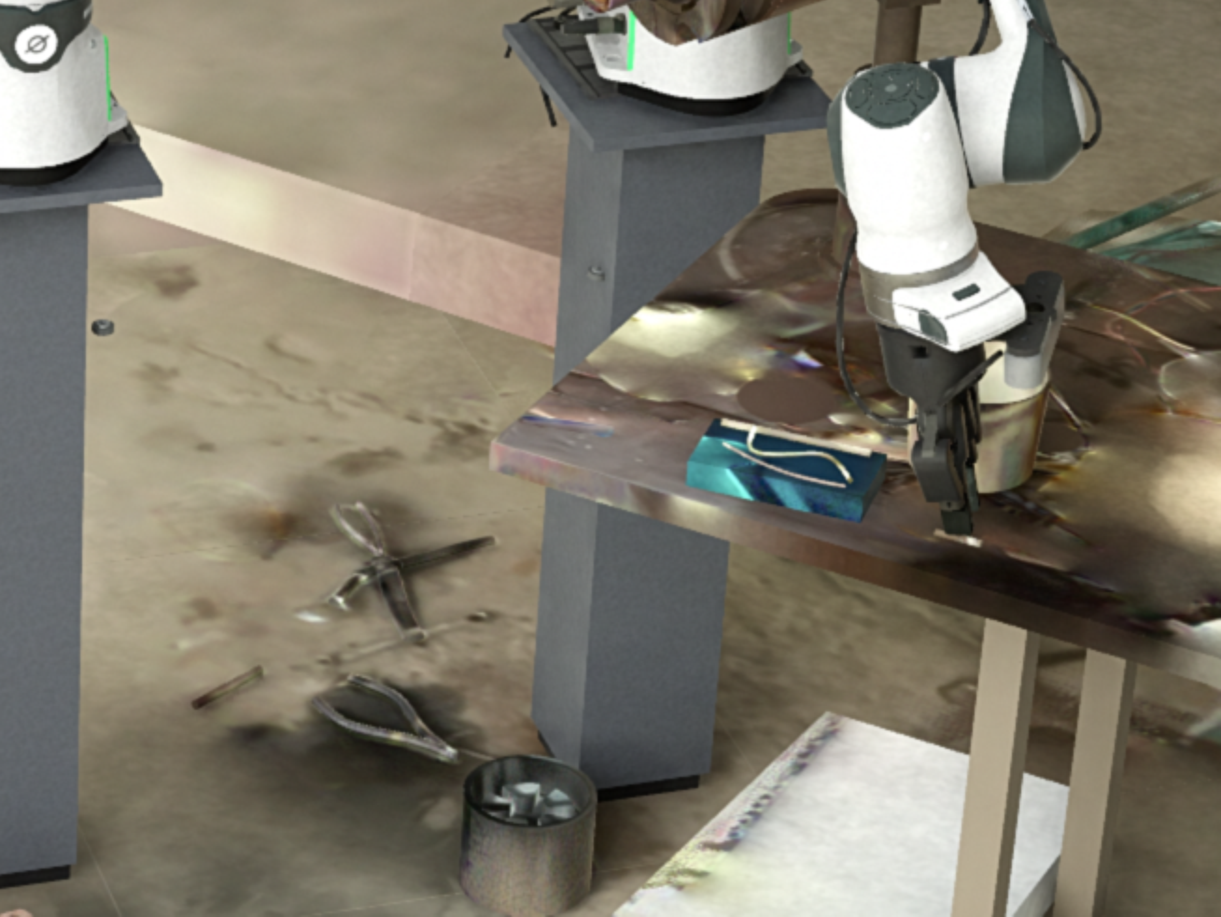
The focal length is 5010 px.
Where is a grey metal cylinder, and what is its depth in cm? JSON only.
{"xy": [527, 837], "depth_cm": 448.3}
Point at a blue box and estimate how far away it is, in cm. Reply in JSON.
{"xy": [798, 493], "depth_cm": 377.3}
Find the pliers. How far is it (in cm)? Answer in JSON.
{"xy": [434, 746], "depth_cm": 474.9}
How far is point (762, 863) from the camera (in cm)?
433.9
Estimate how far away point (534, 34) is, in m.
4.453
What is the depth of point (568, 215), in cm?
451.0
